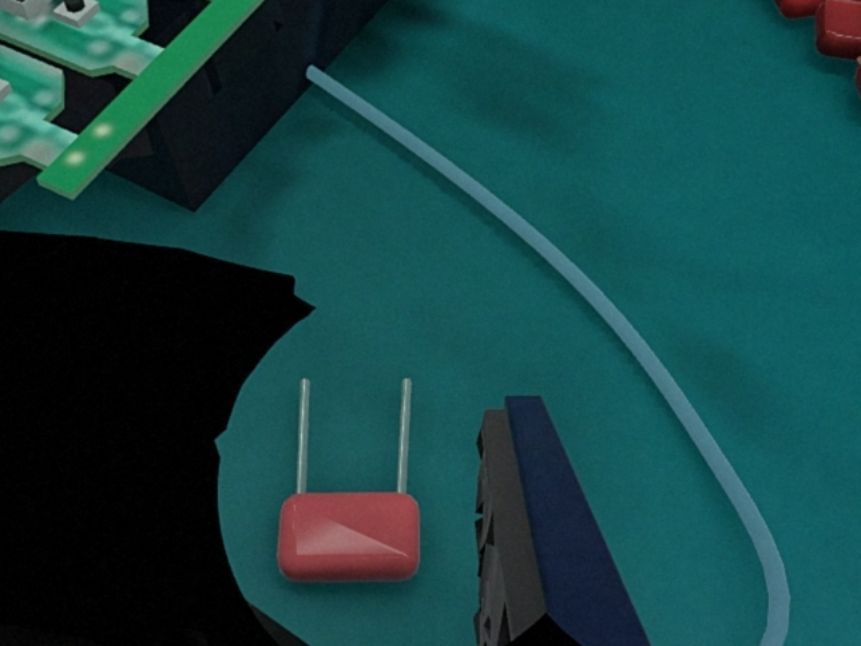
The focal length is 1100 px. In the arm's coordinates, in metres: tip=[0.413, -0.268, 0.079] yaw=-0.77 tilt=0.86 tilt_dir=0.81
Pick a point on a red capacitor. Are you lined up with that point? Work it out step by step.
Red capacitor: pixel (333, 553)
Going straight down, the gripper lands at: (352, 606)
Offset right in the image ~ -0.002 m
Offset up in the image ~ 0.004 m
Image right, in the arm's axes = (cos(yaw), sin(yaw)) = (cos(-0.77), sin(-0.77)) = (0.718, -0.696)
Image up, in the arm's axes = (-sin(yaw), cos(yaw)) = (0.696, 0.718)
Move = offset right * image right + offset up * image up = -0.002 * (0.718, -0.696) + 0.004 * (0.696, 0.718) = (0.001, 0.004) m
New position = tip + move = (0.413, -0.268) + (0.001, 0.004) = (0.414, -0.264) m
Length of the move = sqrt(0.001**2 + 0.004**2) = 0.004 m
Lined up (within 0.02 m)? 0.004 < 0.02, so yes
